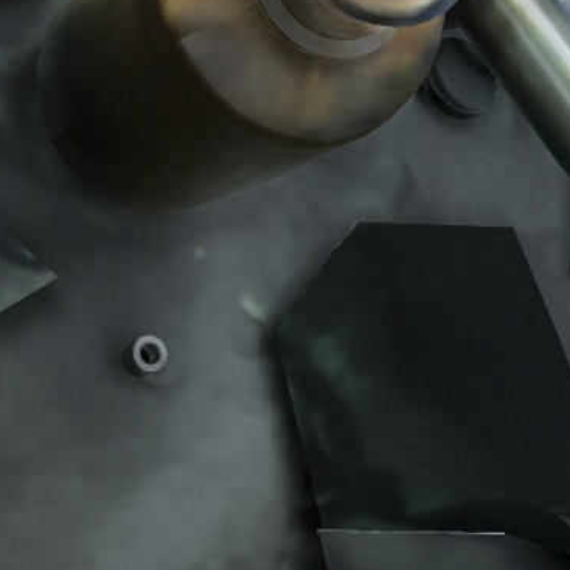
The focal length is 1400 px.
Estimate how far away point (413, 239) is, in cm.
34.4
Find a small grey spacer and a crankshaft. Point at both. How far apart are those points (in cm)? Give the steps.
Small grey spacer: at (157, 357), depth ≈ 32.3 cm
Crankshaft: at (535, 70), depth ≈ 30.0 cm
Gap across the image ≈ 10.2 cm
Depth gap = 32.3 - 30.0 = 2.3 cm
Distance = √(gap across the image² + depth gap²) = √(10.2² + 2.3²) = 10.5 cm
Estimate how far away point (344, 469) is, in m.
0.337
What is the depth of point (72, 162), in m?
0.314
